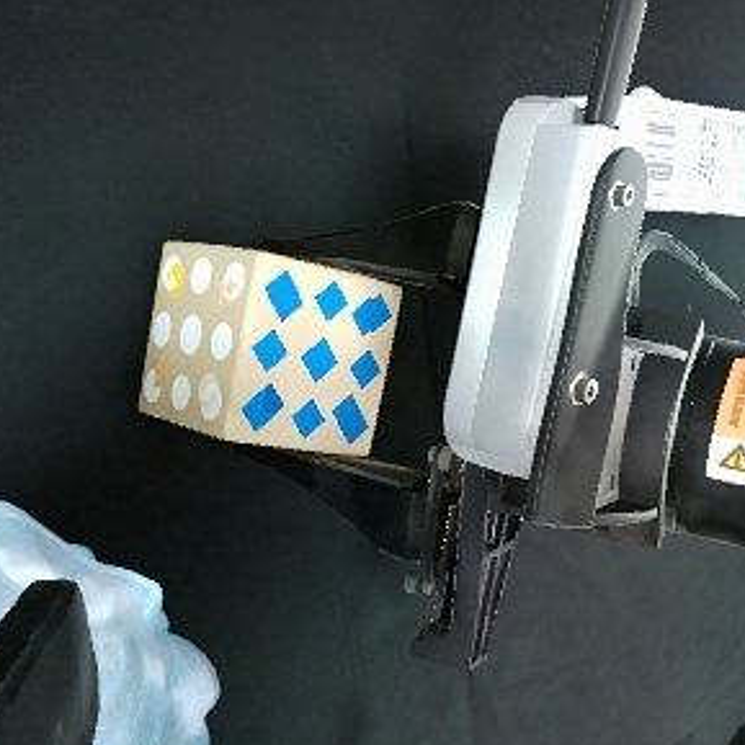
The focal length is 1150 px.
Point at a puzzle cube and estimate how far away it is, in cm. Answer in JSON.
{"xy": [210, 323], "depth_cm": 34.4}
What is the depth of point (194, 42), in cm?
36.7
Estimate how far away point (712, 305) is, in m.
0.576
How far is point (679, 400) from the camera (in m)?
0.300
